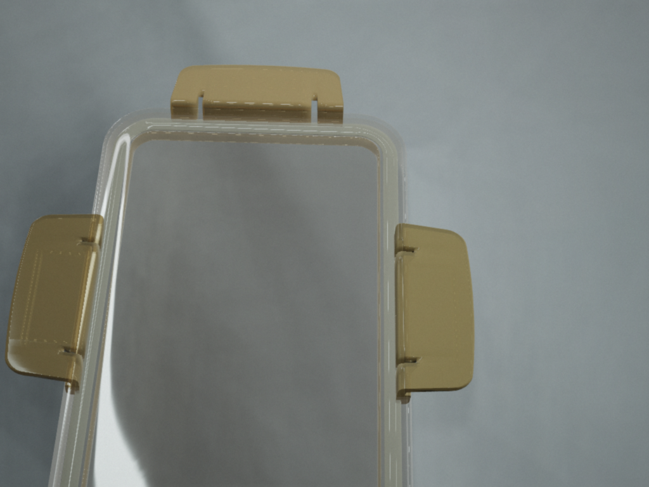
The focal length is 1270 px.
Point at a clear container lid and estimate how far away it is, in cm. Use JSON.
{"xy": [251, 326], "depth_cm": 41.7}
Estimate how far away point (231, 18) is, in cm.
52.1
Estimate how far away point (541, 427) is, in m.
0.41
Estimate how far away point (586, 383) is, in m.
0.42
